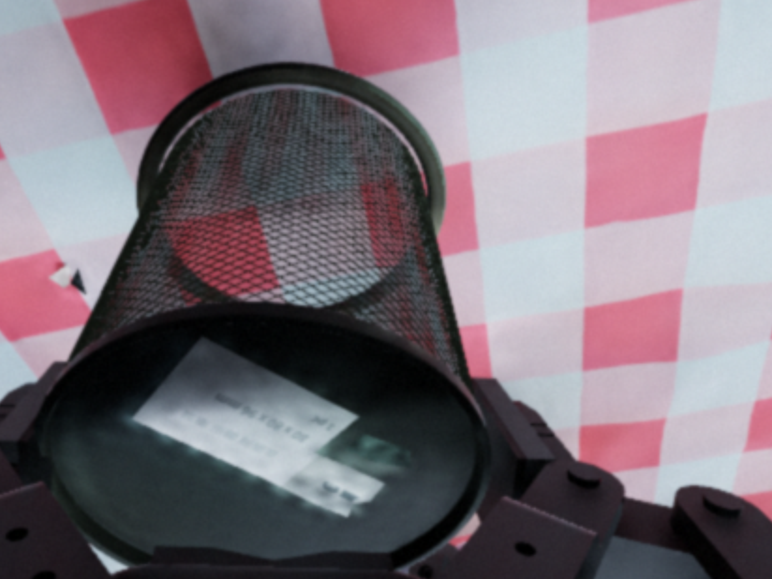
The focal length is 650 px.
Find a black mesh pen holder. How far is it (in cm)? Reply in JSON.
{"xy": [250, 330], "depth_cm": 10.1}
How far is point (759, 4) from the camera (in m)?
0.20
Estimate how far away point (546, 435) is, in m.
0.13
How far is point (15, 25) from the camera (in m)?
0.21
